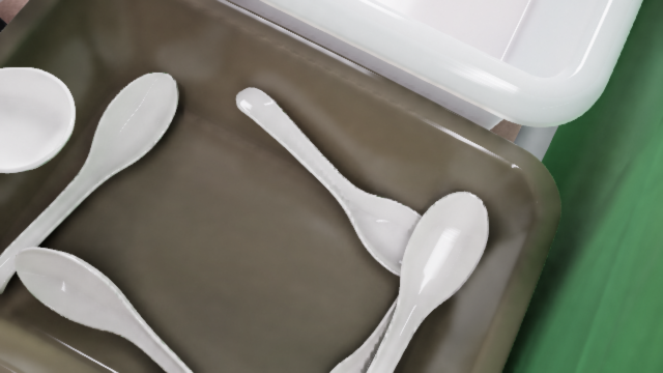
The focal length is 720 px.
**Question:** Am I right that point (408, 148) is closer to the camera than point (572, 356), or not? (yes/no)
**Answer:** no

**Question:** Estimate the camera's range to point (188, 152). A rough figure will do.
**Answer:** It's about 46 cm away.

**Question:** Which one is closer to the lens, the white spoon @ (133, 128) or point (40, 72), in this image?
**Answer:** That would be point (40, 72).

